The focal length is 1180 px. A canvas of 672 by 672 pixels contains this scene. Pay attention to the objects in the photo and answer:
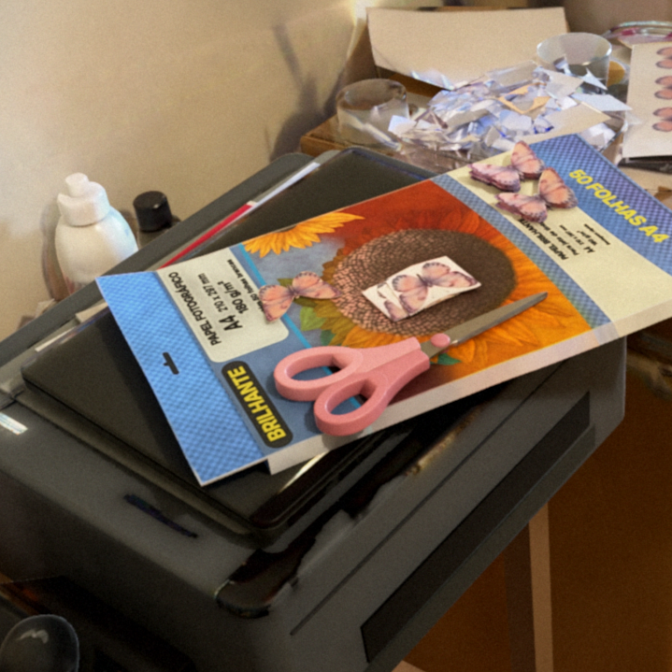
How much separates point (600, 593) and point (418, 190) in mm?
631

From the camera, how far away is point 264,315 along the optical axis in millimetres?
807

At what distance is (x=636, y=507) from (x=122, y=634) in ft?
2.06

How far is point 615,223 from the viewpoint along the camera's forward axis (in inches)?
33.09

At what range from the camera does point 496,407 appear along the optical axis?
2.582 feet

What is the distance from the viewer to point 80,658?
30.13 inches

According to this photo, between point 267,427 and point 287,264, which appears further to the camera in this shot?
point 287,264

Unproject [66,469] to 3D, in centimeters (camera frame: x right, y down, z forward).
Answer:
(-17.5, 8.7, 77.4)

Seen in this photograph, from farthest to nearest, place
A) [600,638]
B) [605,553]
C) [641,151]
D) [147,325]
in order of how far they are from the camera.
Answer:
1. [600,638]
2. [605,553]
3. [641,151]
4. [147,325]

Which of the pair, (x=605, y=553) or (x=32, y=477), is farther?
(x=605, y=553)

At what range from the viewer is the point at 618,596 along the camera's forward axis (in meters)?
1.31

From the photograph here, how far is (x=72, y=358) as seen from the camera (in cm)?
82.3

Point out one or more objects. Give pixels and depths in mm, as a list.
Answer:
- pink scissors [404, 361]: 732 mm
- black mouse [23, 670]: 723 mm

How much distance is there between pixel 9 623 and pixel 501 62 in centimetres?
74.9

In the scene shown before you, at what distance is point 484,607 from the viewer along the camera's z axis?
4.914 ft

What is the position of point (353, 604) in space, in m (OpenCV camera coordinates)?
(0.011, 0.167, 0.727)

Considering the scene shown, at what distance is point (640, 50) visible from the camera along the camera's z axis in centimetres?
117.5

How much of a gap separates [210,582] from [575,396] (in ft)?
1.10
